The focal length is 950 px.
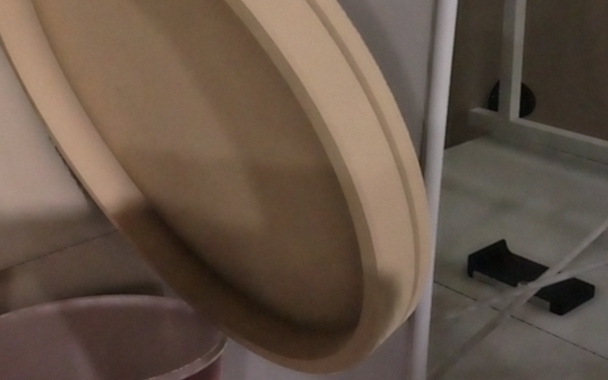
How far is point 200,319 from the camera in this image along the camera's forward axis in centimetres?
32.5

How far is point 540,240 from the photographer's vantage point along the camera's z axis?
939 mm

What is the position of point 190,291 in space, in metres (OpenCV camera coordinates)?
(-0.036, 0.032, 0.303)

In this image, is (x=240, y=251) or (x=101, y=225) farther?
(x=101, y=225)

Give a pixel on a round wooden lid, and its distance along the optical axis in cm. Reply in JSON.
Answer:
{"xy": [185, 86], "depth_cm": 25.0}

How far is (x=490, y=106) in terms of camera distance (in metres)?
1.264

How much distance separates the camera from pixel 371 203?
7.76 inches

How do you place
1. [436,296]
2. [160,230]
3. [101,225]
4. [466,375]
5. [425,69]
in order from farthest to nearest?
[436,296] → [466,375] → [101,225] → [160,230] → [425,69]

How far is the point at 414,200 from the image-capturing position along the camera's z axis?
0.677 feet

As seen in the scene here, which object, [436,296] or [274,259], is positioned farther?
[436,296]

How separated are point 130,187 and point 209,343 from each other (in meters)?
0.058

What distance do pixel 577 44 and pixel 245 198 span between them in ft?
3.951

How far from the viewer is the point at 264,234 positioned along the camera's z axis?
10.43 inches

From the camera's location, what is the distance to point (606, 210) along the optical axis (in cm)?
100.7

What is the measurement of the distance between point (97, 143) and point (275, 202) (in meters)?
0.092

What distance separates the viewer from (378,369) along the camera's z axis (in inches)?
11.12

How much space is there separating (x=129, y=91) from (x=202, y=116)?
0.118 ft

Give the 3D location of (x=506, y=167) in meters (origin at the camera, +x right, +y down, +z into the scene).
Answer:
(0.243, -0.027, 1.132)
